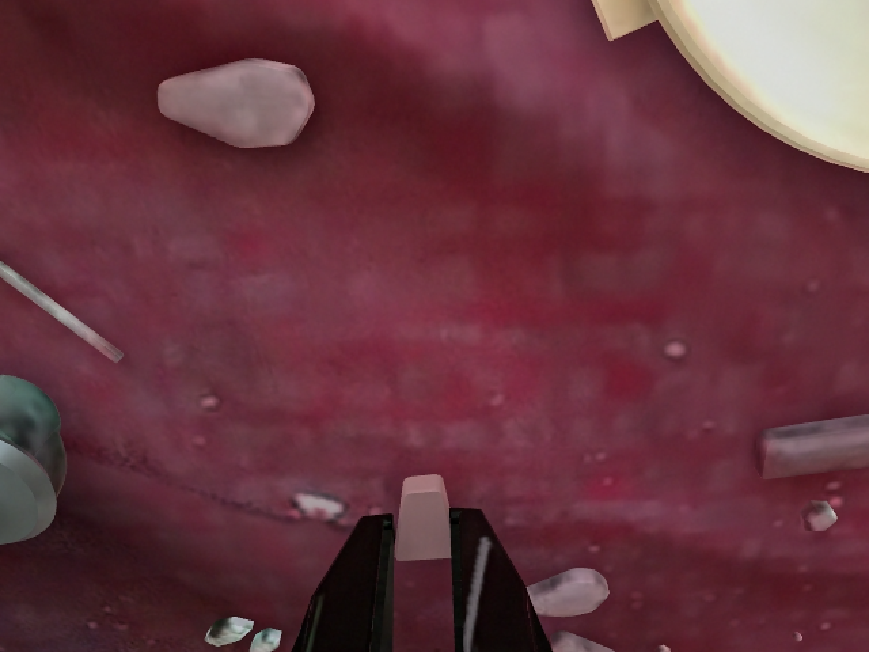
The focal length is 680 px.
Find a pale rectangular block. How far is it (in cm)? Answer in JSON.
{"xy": [839, 448], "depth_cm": 10.8}
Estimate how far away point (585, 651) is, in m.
0.13
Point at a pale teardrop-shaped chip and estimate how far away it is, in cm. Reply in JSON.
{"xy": [217, 98], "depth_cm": 8.3}
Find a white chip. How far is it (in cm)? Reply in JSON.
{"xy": [236, 632], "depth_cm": 13.2}
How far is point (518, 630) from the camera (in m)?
0.07
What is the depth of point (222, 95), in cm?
8.3
